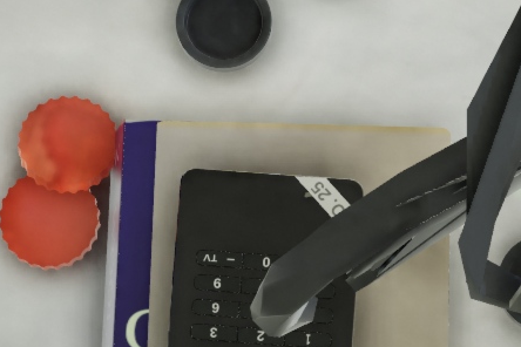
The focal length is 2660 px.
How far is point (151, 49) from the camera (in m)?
0.878
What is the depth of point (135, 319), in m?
0.828
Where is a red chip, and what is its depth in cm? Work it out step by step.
Position in the image: (53, 141)
Edges: (17, 144), (114, 144)
Span in pixels = 114 - 17 = 97 px
True span ~ 3.1 cm
Distance from the camera = focal length * true span / span in pixels = 2660 * 3.1 / 97 = 85.0 cm
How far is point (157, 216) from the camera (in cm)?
83.6
